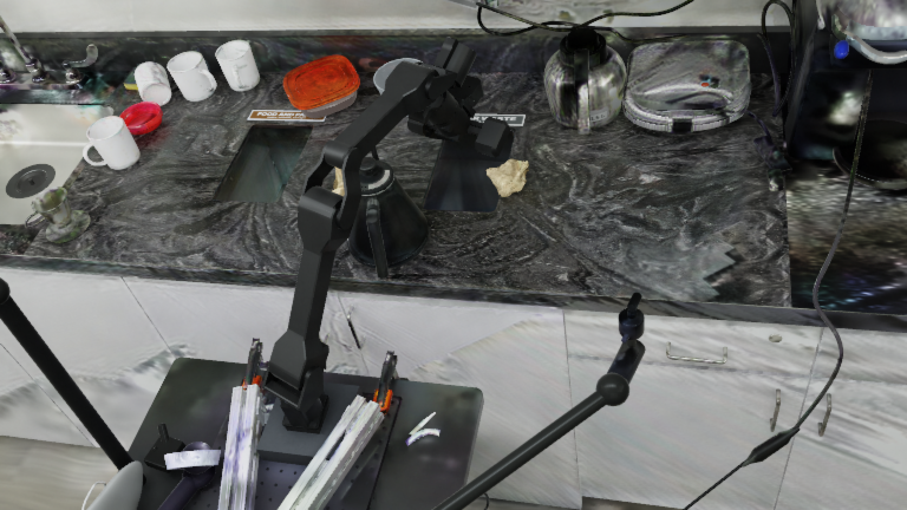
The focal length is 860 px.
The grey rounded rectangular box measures 0.2 metres across.
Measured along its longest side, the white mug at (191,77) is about 0.1 metres.
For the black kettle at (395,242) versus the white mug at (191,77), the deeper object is the white mug.
